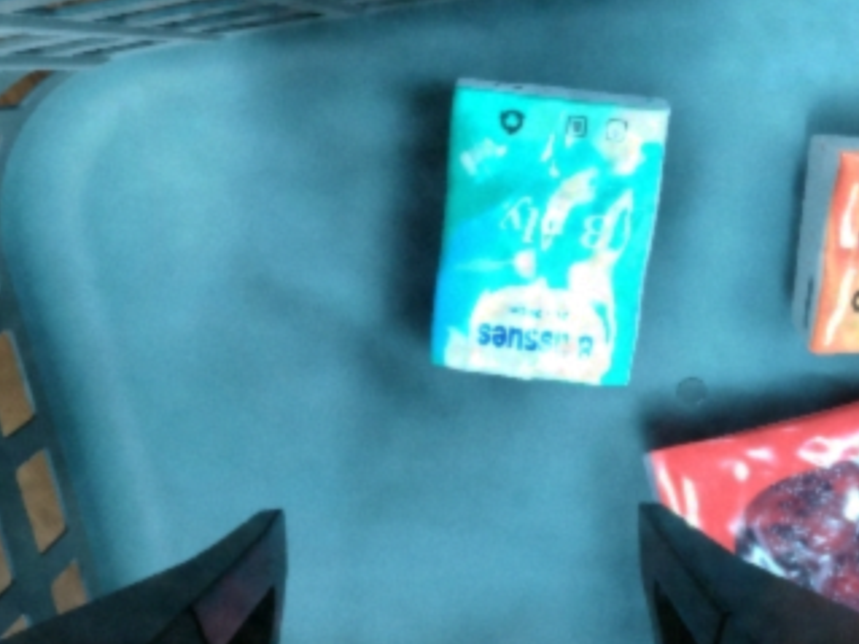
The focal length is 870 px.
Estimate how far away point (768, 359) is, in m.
0.237
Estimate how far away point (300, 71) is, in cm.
22.8
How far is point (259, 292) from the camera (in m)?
0.246
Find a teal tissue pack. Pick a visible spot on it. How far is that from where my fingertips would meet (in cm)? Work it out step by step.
Where the fingertips would meet: at (462, 547), depth ≈ 16.7 cm
Teal tissue pack: at (547, 281), depth ≈ 21.0 cm
Forward = object depth − fingertip depth = 21.0 − 16.7 = 4.3 cm
Right of the fingertips ≈ 2.1 cm
Down from the fingertips ≈ -4.8 cm
Distance = √(forward² + right² + down²) = √(4.3² + 2.1² + (-4.8)²) = 6.8 cm
